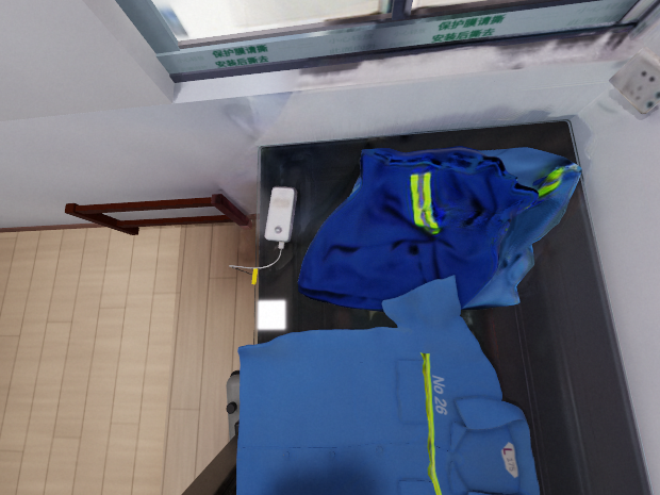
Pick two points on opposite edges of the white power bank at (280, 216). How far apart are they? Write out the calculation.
True span ≈ 15.9 cm
Endpoints: (277, 241), (285, 186)
Span in the image = √((285 − 277)² + (241 − 186)²) = 56 px
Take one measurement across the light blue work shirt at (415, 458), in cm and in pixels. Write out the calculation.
True span ≈ 68.0 cm
Endpoints: (236, 458), (534, 458)
Span in the image = 534 − 236 = 298 px
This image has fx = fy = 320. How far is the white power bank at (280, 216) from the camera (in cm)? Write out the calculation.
Depth = focal length × true span / span in the image = 320 × 15.9 / 56 = 90.9 cm
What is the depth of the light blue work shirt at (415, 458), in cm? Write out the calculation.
Depth = focal length × true span / span in the image = 320 × 68.0 / 298 = 73.0 cm
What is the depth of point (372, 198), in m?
0.864
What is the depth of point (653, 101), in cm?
60.6
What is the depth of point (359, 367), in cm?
80.0
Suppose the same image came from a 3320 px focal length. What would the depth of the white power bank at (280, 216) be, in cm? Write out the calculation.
Depth = focal length × true span / span in the image = 3320 × 15.9 / 56 = 942.6 cm
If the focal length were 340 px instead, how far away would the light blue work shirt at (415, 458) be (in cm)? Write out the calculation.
Depth = focal length × true span / span in the image = 340 × 68.0 / 298 = 77.6 cm
